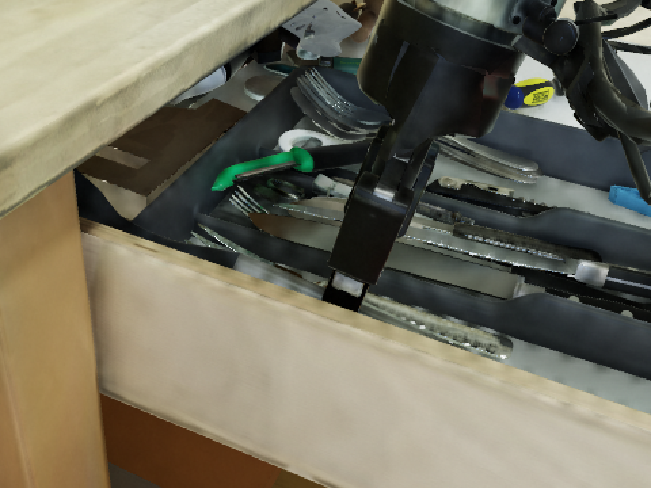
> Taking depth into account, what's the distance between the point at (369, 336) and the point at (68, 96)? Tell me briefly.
The Euclidean distance from the point at (369, 336) to the point at (68, 96) measures 16.9 cm.
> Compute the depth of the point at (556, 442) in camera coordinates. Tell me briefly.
Measured from the camera, the point at (556, 442) is 35.9 cm away.
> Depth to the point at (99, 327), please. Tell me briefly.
The point at (99, 327) sits 44.6 cm from the camera.
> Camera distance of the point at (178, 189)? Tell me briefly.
From the viewpoint of this photo, the point at (178, 189) is 54.6 cm away.
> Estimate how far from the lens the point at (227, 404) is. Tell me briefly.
The distance between the lens and the point at (227, 404) is 43.7 cm.
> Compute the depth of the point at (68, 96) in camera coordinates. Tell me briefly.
From where the picture was taken, the point at (68, 96) is about 32.4 cm away.
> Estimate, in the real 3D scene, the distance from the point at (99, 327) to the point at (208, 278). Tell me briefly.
The real-world distance between the point at (99, 327) and the point at (208, 278) is approximately 9.3 cm.
